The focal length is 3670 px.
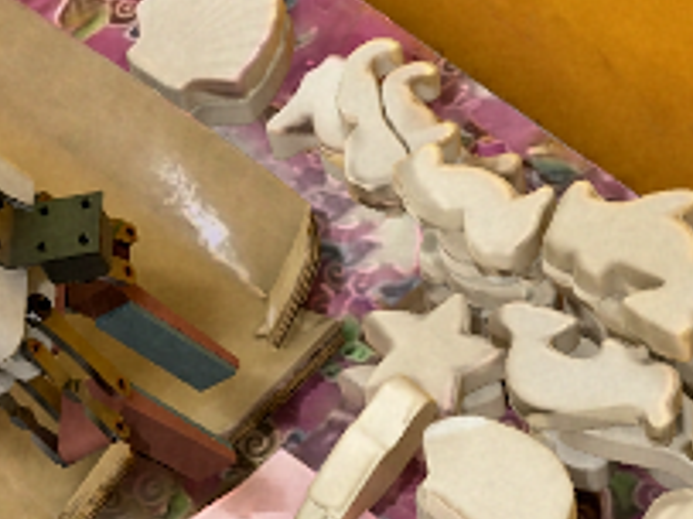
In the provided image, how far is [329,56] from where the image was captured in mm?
1665

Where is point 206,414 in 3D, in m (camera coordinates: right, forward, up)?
(-0.058, 1.527, -0.065)

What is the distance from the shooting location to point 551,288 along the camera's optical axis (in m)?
1.53

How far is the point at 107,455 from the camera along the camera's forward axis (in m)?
1.53

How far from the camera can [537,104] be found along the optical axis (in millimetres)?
1746

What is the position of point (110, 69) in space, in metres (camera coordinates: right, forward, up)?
(-0.104, 1.614, 0.084)

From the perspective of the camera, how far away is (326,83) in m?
1.62

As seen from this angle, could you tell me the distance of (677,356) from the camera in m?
1.47

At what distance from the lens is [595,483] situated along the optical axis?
1507 mm

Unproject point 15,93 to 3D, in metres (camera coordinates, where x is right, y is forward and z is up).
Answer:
(-0.149, 1.642, 0.074)

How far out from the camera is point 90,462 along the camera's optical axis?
1536 millimetres

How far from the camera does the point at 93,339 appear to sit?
1566mm

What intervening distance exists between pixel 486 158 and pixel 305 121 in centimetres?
8.7
